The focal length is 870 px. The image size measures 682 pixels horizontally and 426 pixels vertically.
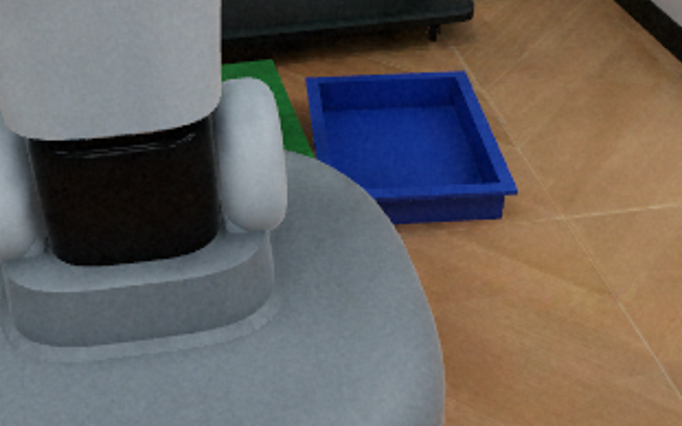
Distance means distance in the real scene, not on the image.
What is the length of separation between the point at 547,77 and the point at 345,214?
93.9 centimetres

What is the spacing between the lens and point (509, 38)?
1880 mm

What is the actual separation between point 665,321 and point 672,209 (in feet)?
0.875

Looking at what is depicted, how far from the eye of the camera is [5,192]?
70.5 cm

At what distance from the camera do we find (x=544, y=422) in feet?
3.462

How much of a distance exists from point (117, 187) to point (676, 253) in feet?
3.002

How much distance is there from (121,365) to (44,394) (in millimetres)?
67

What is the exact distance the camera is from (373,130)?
61.81 inches

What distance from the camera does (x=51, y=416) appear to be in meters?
0.709

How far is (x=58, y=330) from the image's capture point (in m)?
0.746

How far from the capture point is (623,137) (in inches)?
61.75

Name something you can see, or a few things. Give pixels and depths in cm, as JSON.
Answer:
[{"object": "tub", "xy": [426, 143], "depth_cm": 153.7}, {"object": "black stand", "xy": [268, 3], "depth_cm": 180.4}]

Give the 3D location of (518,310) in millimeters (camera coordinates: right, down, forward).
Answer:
(243, 134, 1209)

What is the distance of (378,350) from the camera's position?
0.781 meters

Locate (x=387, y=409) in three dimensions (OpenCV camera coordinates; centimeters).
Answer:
(3.8, 16.6, 74.0)
